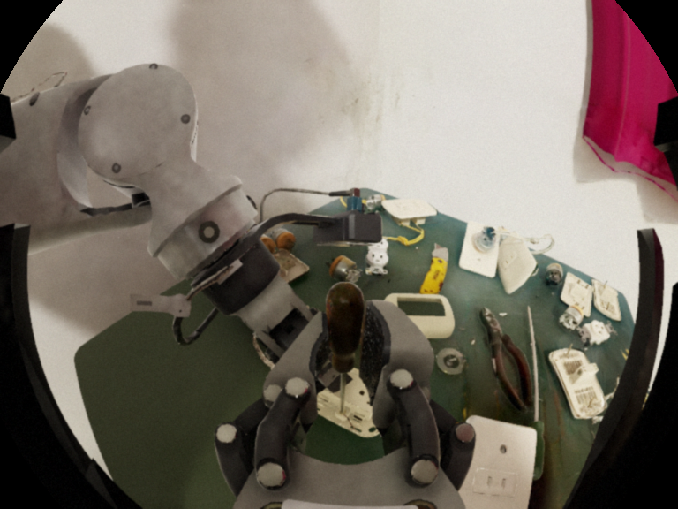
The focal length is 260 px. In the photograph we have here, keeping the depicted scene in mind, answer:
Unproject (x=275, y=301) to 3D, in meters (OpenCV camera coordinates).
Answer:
(-0.038, 0.029, 0.151)

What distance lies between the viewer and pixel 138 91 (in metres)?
0.091

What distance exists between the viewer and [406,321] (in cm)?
9.3

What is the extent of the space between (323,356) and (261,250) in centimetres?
8.3

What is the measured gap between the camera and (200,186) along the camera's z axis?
12.6 centimetres

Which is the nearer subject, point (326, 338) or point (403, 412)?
point (403, 412)

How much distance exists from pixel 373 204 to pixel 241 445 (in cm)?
52.7

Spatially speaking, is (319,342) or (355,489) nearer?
(355,489)

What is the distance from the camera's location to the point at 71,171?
9.7 cm

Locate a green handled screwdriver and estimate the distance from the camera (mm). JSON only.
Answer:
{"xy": [539, 457], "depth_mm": 136}

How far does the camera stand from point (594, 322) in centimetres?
25.2

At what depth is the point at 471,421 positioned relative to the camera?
0.159 m

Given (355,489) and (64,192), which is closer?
(355,489)

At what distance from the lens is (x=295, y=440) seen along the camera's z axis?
68mm

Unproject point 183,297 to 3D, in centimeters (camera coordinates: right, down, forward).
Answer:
(-9.0, 2.5, 13.0)

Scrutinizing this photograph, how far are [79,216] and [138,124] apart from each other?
6.2 centimetres

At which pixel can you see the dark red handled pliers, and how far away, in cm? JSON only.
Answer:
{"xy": [523, 364], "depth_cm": 23.5}

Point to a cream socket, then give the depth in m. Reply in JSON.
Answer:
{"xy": [576, 386], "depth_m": 0.198}

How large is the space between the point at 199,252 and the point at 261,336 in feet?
0.209

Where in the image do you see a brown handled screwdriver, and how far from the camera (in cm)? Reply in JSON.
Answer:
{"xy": [350, 321], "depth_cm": 11.3}

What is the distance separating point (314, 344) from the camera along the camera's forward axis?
0.349 ft

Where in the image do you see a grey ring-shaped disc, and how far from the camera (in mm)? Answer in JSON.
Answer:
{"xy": [444, 370], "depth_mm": 252}
